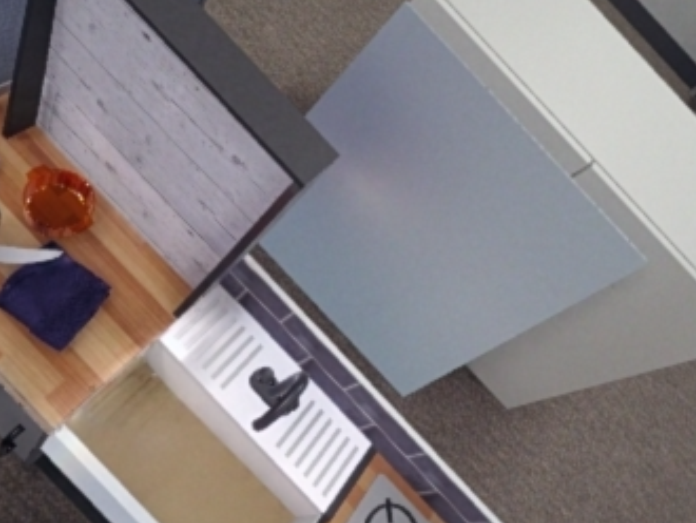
**What's the distance from my viewpoint to the purple rag at (66, 285)? Measure in centimetres. No need to be exact. Say it as you would aloud.**
seventy-eight centimetres

**Report the depth value at the orange-red container at (47, 190). Measure in centimetres. No need to be exact. Say it as you would aloud.**
eighty-two centimetres

**Given point (656, 171) and point (15, 308), return the one closer to the camera.**
point (15, 308)

**Which sits further from the lens, point (300, 420) or point (513, 81)?**
point (513, 81)

**So how far away from us is point (517, 509) in this picture? Measure in centimetres. No need to be exact. Say it as you would aloud.**
one hundred sixty-six centimetres

**Checking: how far is point (11, 117) from my camera right now? Measure in centimetres. No need to be exact. Say it as you would aloud.**
seventy-eight centimetres

